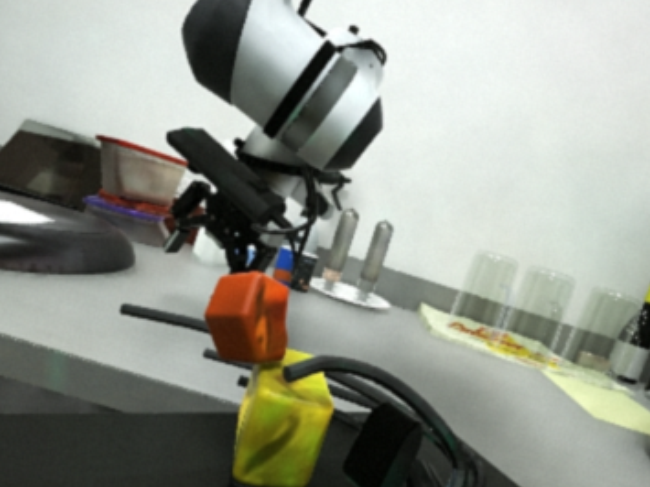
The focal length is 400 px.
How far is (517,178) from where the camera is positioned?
1076 millimetres

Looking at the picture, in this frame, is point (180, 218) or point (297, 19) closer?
point (297, 19)

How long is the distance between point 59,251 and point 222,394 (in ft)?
1.16

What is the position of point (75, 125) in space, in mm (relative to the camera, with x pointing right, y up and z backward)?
(-667, 311, -1189)

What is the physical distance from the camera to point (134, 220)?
3.010 feet

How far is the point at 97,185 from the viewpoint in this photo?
1.11m

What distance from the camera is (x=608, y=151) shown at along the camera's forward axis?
1049 mm

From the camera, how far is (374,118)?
36.7 cm

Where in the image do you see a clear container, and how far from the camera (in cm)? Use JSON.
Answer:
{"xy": [616, 341], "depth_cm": 79.7}

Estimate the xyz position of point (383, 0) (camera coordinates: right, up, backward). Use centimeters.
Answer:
(16.0, 62.8, -109.7)

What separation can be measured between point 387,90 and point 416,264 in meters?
0.48

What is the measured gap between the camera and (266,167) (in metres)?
0.45

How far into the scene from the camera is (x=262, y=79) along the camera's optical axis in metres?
0.34

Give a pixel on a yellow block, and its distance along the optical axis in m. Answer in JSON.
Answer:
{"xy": [266, 443], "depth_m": 0.168}

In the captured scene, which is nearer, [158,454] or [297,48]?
[158,454]

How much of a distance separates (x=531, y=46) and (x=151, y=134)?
1.05 meters

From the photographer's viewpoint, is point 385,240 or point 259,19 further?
point 385,240

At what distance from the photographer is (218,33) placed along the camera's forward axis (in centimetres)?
32.8

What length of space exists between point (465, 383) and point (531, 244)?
0.65m
